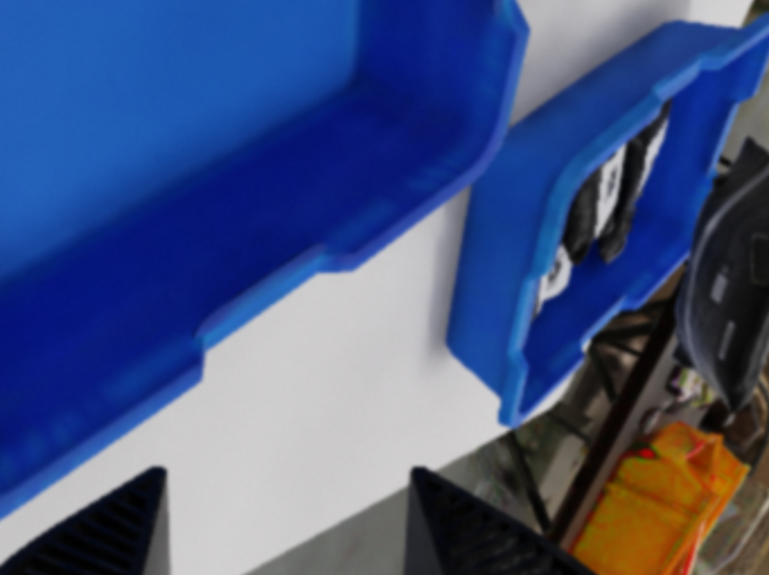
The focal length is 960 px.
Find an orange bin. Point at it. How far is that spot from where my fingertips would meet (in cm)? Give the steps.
Where the fingertips would meet: at (287, 519), depth: about 18.5 cm
Orange bin: at (673, 519), depth: about 153.8 cm
Ahead = object depth - fingertip depth = 153.8 - 18.5 = 135.3 cm
Right of the fingertips: about 65.9 cm
Down from the fingertips: about 33.3 cm
Straight-line distance = sqrt(ahead^2 + right^2 + down^2) = sqrt(135.3^2 + 65.9^2 + 33.3^2) = 154.1 cm
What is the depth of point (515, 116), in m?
0.65
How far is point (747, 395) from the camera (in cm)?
49.7
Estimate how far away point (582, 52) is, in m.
0.68
